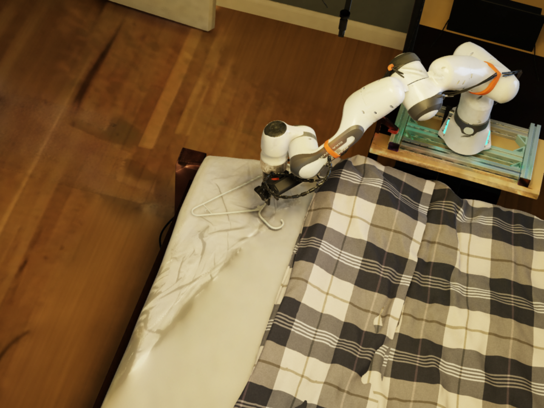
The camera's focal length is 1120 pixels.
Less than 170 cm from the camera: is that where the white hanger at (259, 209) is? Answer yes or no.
no

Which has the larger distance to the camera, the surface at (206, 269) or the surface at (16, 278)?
the surface at (16, 278)

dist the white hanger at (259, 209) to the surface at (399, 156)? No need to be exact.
53 cm

